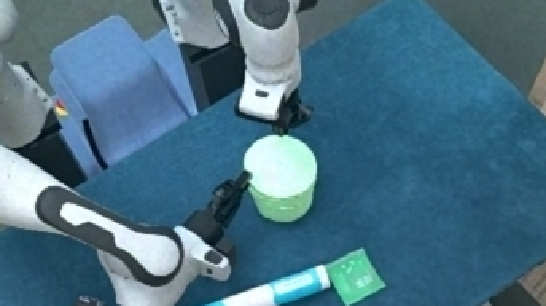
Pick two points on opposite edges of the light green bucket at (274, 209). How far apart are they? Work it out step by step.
Physical span ~ 11.3 cm
Edges: (256, 205), (311, 196)
Span in the image = sqrt((311 - 256)**2 + (205 - 196)**2) = 56 px
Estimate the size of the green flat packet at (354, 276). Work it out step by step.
Physical span ~ 9.0 cm
Edges: (345, 256), (364, 296)
Span in the image = sqrt((364 - 345)**2 + (296 - 256)**2) = 44 px
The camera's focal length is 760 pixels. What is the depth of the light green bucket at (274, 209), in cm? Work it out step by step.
Distance = focal length * physical span / span in the image = 760 * 11.3 / 56 = 153.4 cm
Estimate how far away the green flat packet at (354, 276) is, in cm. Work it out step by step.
Distance = focal length * physical span / span in the image = 760 * 9.0 / 44 = 155.5 cm
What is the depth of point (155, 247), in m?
1.205
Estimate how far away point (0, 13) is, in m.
1.366
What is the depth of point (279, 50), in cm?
113.5
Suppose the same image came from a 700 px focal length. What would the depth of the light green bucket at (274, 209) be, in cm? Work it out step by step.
Distance = focal length * physical span / span in the image = 700 * 11.3 / 56 = 141.3 cm
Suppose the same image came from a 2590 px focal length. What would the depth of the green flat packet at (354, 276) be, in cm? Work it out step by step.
Distance = focal length * physical span / span in the image = 2590 * 9.0 / 44 = 529.8 cm
